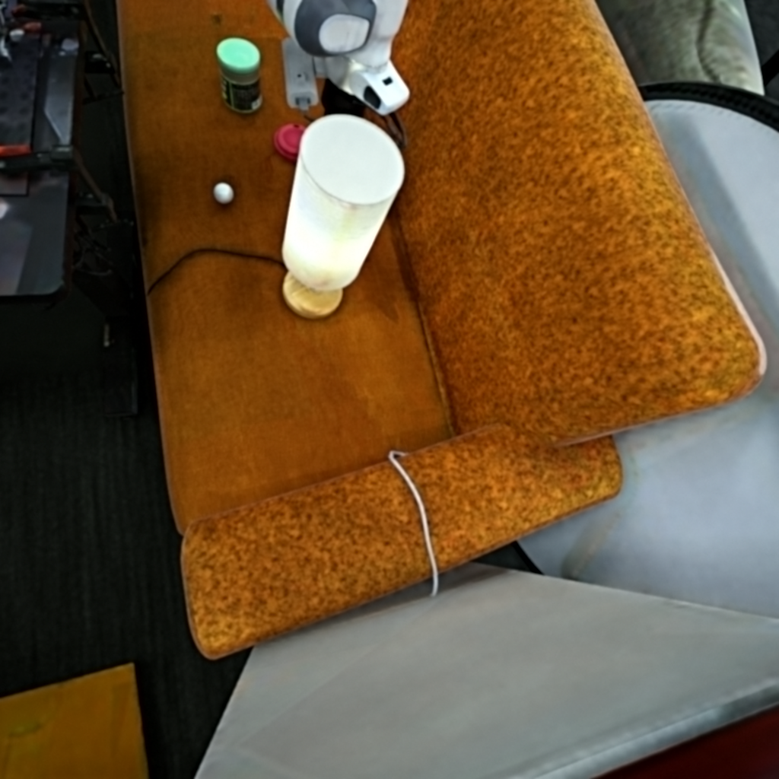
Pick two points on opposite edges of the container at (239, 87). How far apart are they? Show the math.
Real size ≈ 8.2 cm
Edges: (222, 88), (260, 86)
Size in the image = √((260 - 222)² + (88 - 86)²) = 38 px
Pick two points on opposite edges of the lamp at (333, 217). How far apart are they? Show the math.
Real size ≈ 13.9 cm
Edges: (289, 210), (380, 225)
Size in the image = √((380 - 289)² + (225 - 210)²) = 92 px
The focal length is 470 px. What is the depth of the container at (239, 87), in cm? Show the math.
Distance = focal length · real size / size in the image = 470 · 8.2 / 38 = 101.4 cm
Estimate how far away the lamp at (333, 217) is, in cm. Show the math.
Distance = focal length · real size / size in the image = 470 · 13.9 / 92 = 71.0 cm
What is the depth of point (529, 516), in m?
0.791
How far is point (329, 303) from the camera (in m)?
0.967
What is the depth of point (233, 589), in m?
0.677
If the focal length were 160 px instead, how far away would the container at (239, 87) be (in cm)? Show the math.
Distance = focal length · real size / size in the image = 160 · 8.2 / 38 = 34.5 cm
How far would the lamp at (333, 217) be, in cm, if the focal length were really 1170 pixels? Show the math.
Distance = focal length · real size / size in the image = 1170 · 13.9 / 92 = 176.8 cm
